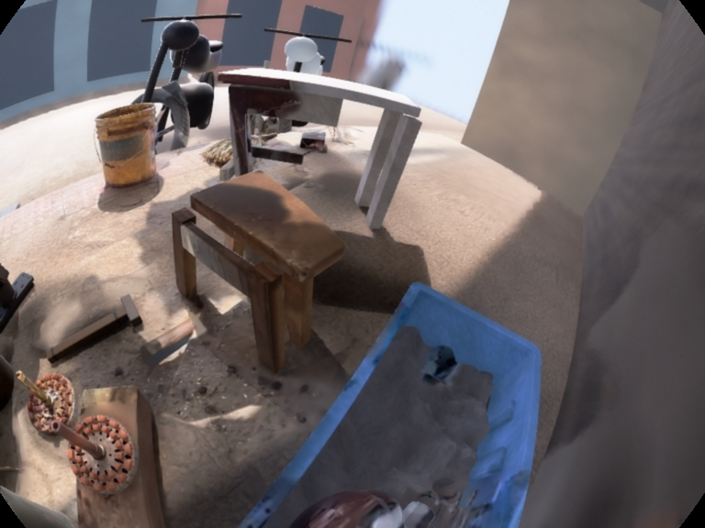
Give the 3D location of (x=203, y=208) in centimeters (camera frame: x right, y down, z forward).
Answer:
(-26.7, -9.9, 46.5)

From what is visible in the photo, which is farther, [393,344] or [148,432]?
[393,344]

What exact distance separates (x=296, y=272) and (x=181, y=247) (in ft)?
0.91

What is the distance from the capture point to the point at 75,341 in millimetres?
390

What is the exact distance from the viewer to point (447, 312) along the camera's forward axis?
0.55m

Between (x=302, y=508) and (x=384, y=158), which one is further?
(x=384, y=158)

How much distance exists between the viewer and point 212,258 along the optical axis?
0.45m

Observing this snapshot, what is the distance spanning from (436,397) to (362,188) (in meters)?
0.76

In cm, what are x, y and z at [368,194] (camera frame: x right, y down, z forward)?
(6.0, -25.8, 105.5)

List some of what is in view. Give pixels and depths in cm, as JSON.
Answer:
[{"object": "rusty metal bucket", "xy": [123, 145], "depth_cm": 76.7}, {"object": "black motorcycle", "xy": [184, 111], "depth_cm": 121.2}, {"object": "orange segmented disc", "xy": [90, 445], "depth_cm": 21.2}, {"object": "small stator", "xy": [57, 394], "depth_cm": 30.1}, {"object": "wooden bench", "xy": [249, 93], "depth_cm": 61.0}]

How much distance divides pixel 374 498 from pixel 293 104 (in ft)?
2.59

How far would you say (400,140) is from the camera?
2.295ft

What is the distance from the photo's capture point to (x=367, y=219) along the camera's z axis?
100.2 cm

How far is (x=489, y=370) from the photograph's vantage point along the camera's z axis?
565 millimetres

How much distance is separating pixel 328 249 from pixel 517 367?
46.3cm

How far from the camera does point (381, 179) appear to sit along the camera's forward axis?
85.0cm

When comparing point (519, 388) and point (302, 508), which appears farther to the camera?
point (519, 388)

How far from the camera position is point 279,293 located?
1.423 ft
